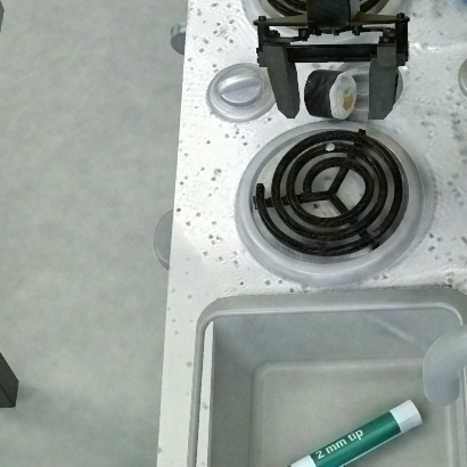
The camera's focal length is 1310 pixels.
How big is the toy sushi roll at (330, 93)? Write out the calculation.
True size ~ 4.1 cm
Edges: (304, 90), (356, 97)
Size in pixels = sqrt((356 - 304)**2 + (97 - 90)**2) = 52 px
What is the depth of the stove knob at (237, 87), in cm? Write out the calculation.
True size ~ 3.6 cm
Edges: (216, 87), (264, 87)
Size in pixels = 264 - 216 = 48 px
Distance = focal length * true size / size in pixels = 1310 * 3.6 / 48 = 98.2 cm
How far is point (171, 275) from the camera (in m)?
0.91
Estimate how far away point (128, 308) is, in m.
1.59
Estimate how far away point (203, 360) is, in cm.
86.5
